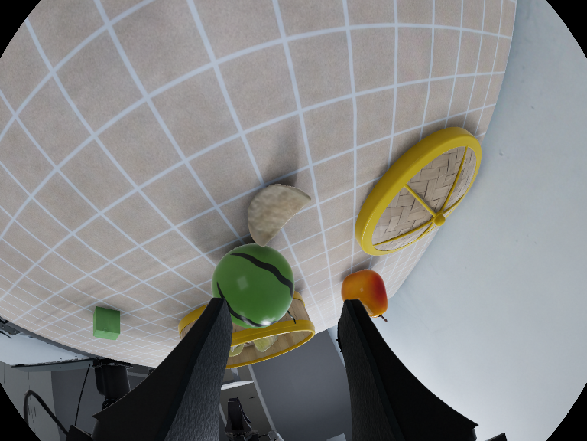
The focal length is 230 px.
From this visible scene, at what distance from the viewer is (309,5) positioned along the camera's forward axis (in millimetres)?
83

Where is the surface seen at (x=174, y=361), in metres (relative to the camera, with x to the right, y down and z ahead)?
(-0.037, 0.044, 0.056)

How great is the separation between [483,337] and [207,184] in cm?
57.1

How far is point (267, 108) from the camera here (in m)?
0.125

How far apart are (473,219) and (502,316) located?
19.7 cm

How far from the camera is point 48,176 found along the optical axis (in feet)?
0.282

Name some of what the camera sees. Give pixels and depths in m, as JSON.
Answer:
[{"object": "yellow rimmed bamboo steamer lid", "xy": [423, 171], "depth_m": 0.199}, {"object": "green striped watermelon", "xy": [249, 272], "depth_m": 0.171}, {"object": "orange red pear", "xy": [372, 284], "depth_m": 0.350}, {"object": "green block", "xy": [109, 330], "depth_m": 0.194}, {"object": "beige dumpling", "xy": [266, 210], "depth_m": 0.170}]

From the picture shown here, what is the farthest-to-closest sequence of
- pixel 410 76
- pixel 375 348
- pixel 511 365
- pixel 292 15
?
1. pixel 511 365
2. pixel 410 76
3. pixel 292 15
4. pixel 375 348

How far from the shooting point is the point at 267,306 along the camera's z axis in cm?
16.9

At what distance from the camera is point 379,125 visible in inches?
6.43

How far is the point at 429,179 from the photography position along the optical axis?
20.7 cm

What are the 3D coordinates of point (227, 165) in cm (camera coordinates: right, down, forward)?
(-4.3, -3.6, 14.5)

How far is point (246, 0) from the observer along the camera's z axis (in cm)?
7.3

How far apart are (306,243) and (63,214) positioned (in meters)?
0.235

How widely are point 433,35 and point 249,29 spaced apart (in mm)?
135

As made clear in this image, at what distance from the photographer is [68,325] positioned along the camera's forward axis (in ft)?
0.671

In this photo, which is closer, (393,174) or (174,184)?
(174,184)

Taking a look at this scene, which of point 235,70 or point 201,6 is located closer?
point 201,6
